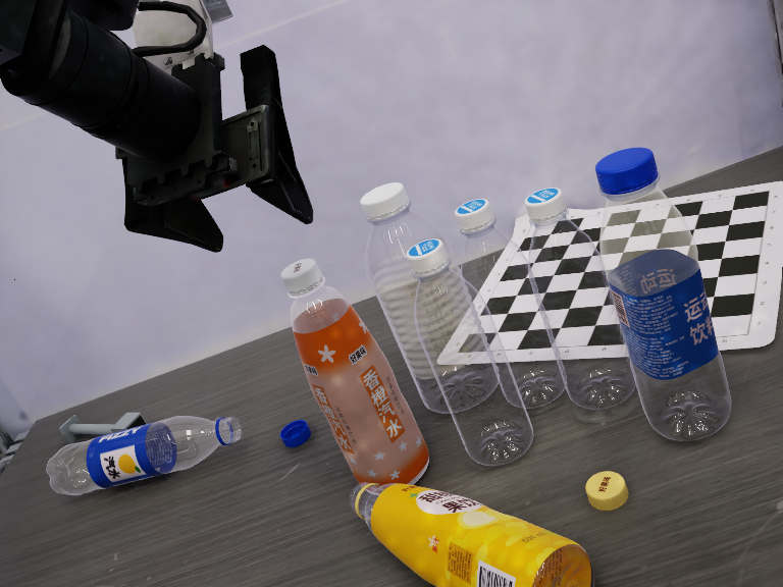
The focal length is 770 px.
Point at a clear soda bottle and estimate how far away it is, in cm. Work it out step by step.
Location: (141, 444)
Edges: (50, 477), (241, 426)
Span in the image = √((241 − 50)² + (477 − 426)²) = 198 px
Actual span ≈ 22.2 cm
Distance = focal length × actual span / span in the image = 770 × 22.2 / 198 = 86.3 cm
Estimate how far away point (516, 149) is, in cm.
101.4
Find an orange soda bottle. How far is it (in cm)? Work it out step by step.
Location: (358, 368)
Edges: (318, 404), (391, 368)
Span in the image = √((391 − 318)² + (404 − 368)²) = 81 px
Actual span ≈ 6.9 cm
Distance = focal length × actual span / span in the image = 770 × 6.9 / 81 = 65.6 cm
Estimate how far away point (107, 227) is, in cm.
102.2
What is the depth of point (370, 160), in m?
1.01
